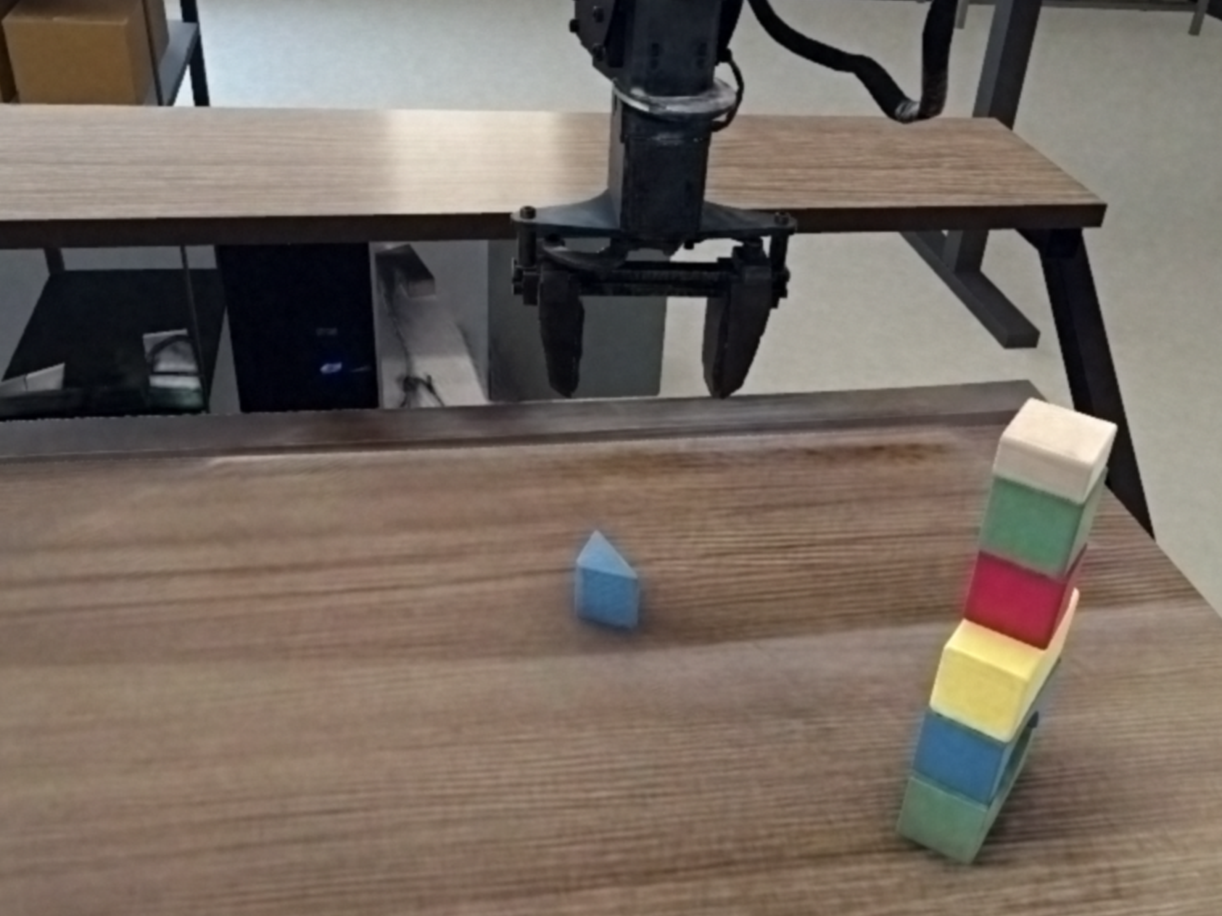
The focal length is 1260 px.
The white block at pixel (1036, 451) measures 3.4 centimetres across.
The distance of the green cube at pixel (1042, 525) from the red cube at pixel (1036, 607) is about 3.2 centimetres.
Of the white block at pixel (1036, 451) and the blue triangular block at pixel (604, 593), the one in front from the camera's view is the white block.
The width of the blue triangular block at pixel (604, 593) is 2.8 centimetres.
